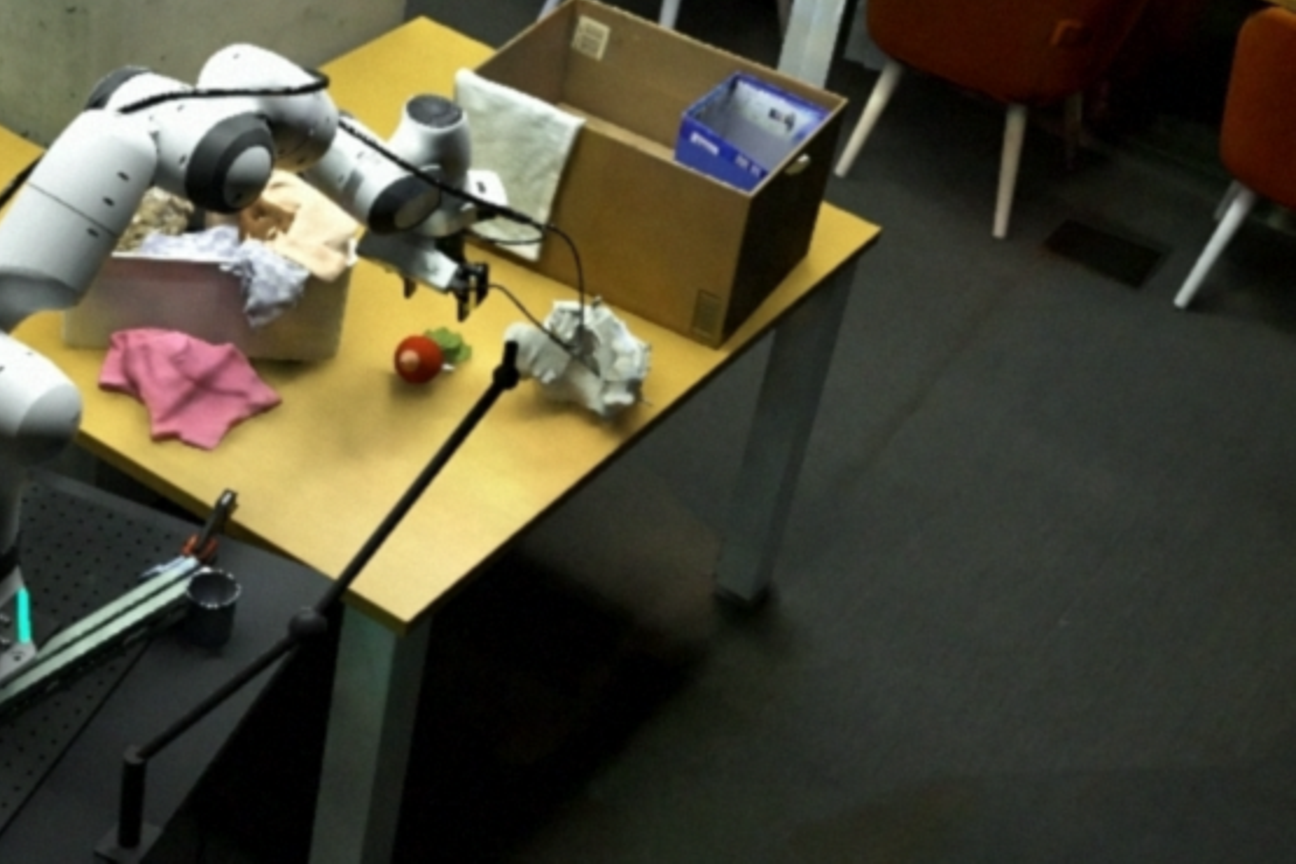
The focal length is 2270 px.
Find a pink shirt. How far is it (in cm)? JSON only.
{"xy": [171, 372], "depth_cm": 287.4}
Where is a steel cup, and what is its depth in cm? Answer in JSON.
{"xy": [220, 596], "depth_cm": 257.8}
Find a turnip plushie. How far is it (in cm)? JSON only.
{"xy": [414, 351], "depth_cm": 299.9}
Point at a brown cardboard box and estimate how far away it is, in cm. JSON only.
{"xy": [741, 253], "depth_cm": 312.5}
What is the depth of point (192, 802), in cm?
333.8
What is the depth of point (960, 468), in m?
4.328
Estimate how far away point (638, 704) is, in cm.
365.6
